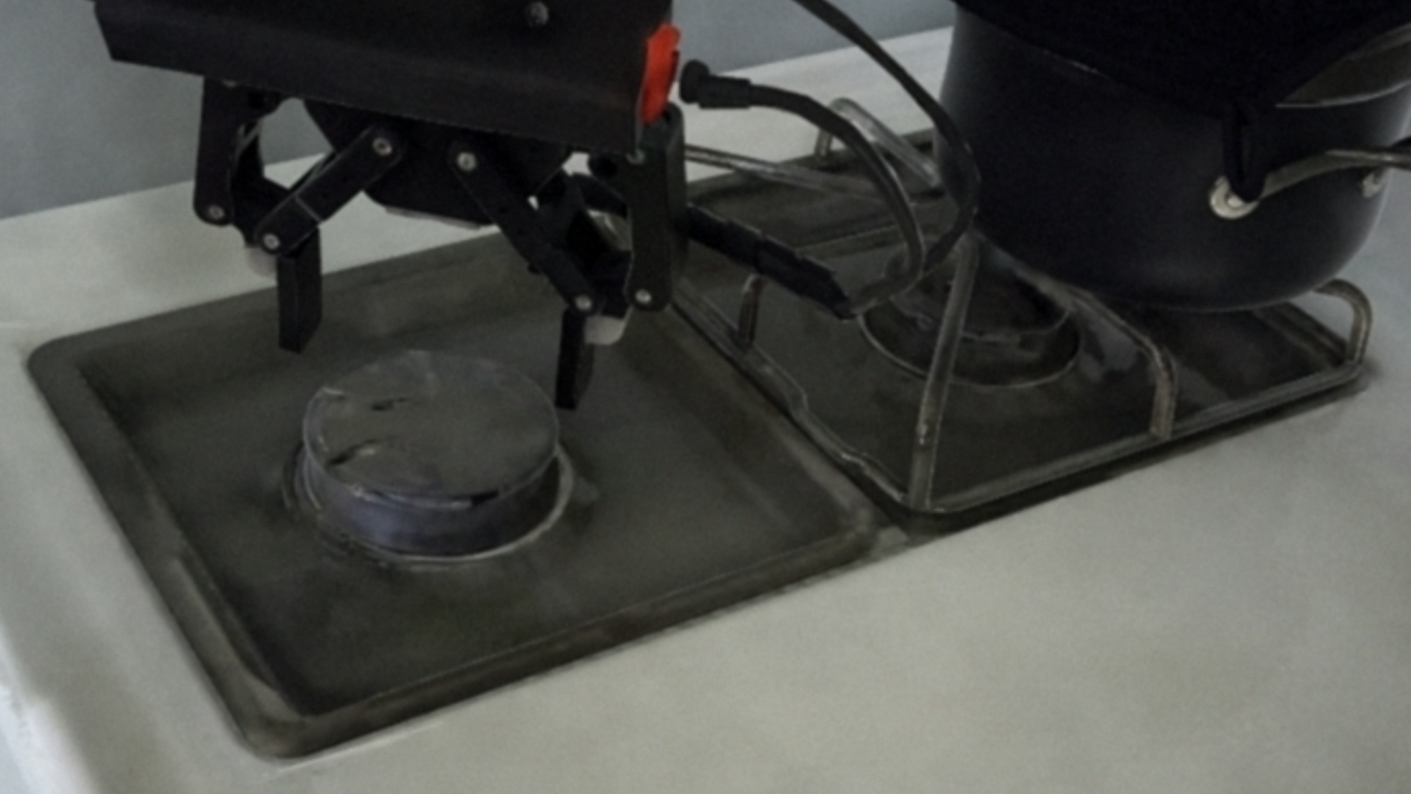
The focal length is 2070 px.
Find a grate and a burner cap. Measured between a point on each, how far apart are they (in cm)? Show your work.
Grate: pixel (1153, 351), depth ≈ 70.9 cm
Burner cap: pixel (431, 423), depth ≈ 68.3 cm
Offset in the image plane ≈ 24.6 cm
Depth offset = 70.9 - 68.3 = 2.6 cm
Distance = sqrt(offset in the image plane^2 + depth offset^2) = sqrt(24.6^2 + 2.6^2) = 24.7 cm
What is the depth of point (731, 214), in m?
0.842
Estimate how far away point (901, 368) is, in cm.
77.7
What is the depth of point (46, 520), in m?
0.627
